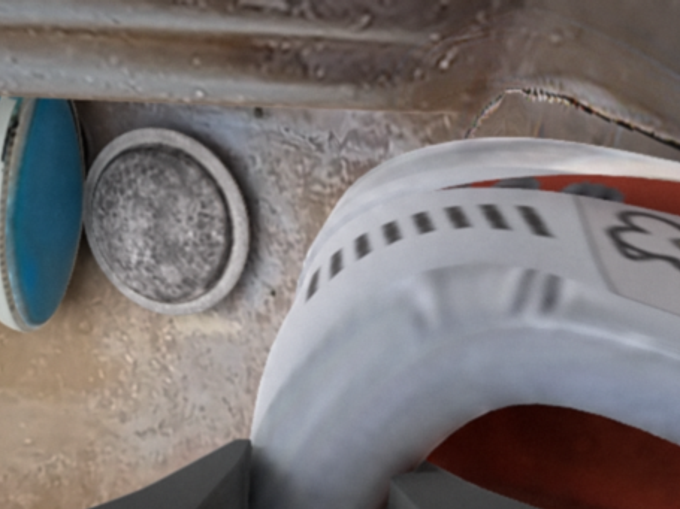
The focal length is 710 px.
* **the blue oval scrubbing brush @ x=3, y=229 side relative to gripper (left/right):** left
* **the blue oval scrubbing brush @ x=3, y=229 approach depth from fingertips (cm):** 23.6
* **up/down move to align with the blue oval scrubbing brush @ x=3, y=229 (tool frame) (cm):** down: 1.7
